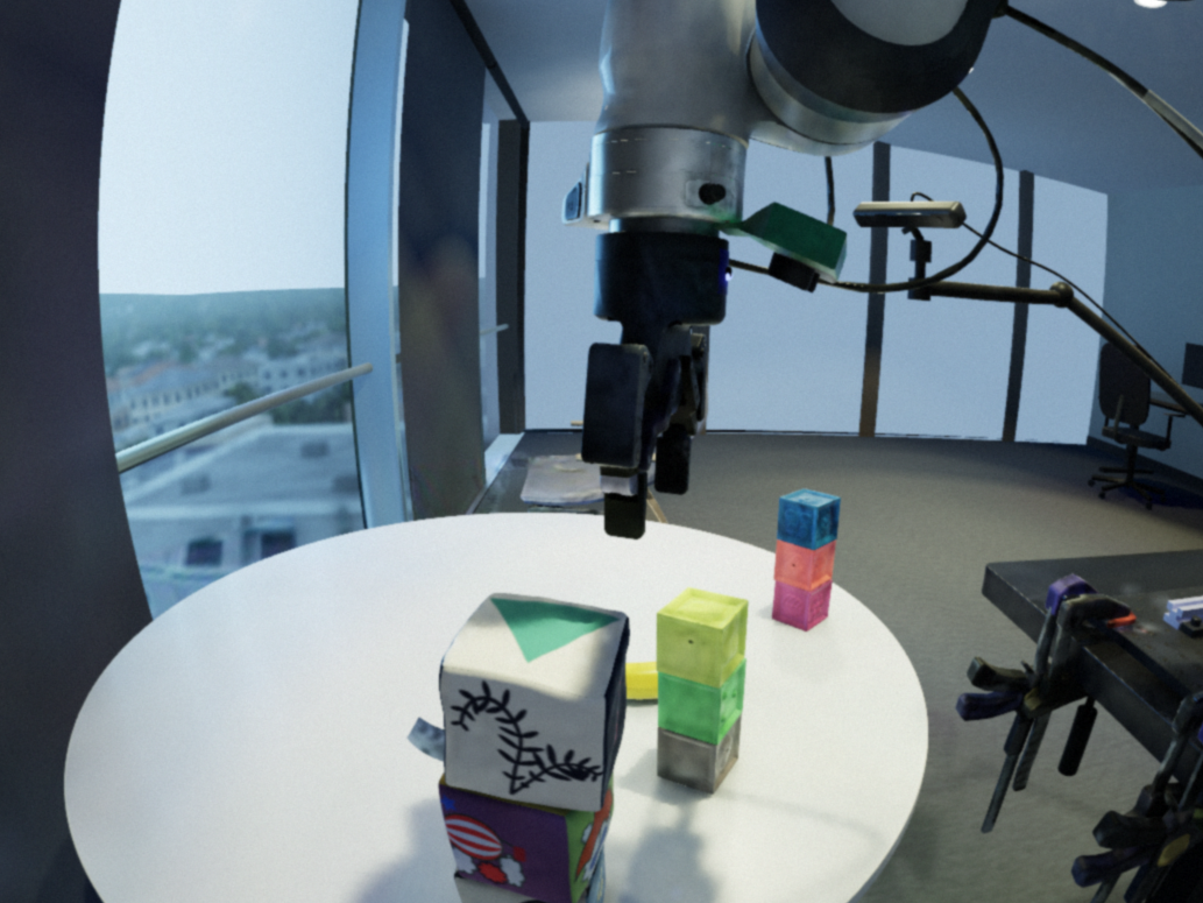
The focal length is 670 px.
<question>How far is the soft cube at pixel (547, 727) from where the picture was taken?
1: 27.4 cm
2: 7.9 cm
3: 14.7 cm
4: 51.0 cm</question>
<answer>1</answer>
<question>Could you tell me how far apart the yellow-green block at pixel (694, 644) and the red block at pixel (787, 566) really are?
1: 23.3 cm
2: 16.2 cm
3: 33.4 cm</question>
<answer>3</answer>
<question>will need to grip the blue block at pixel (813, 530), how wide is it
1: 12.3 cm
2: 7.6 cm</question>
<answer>2</answer>
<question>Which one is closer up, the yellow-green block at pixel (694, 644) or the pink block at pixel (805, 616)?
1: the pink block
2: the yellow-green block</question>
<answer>2</answer>
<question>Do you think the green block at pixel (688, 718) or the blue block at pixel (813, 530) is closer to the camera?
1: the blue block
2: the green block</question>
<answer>2</answer>
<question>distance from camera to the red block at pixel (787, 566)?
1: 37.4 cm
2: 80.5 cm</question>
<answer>2</answer>
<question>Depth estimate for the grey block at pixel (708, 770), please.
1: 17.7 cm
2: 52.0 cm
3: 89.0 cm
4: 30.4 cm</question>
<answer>2</answer>
